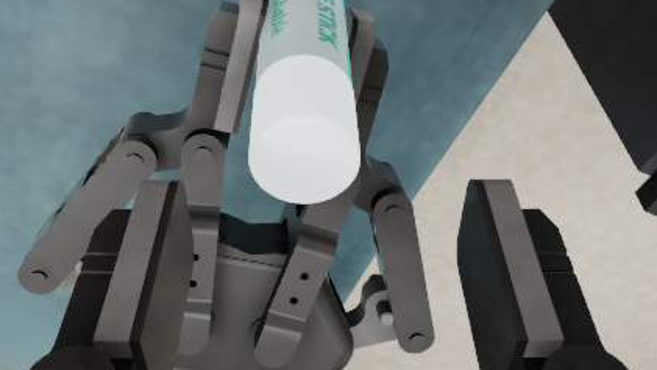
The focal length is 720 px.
For this image, determine the depth of the point at column 308, row 194.
A) 8.7 centimetres B) 15.5 centimetres
B
Checking: how far is the point at column 423, row 7 from my camera right now?
A) 56.5 centimetres B) 37.9 centimetres
B
Who is nearer to the camera, the point at column 306, row 217 or the point at column 462, row 3?
A) the point at column 462, row 3 B) the point at column 306, row 217
B
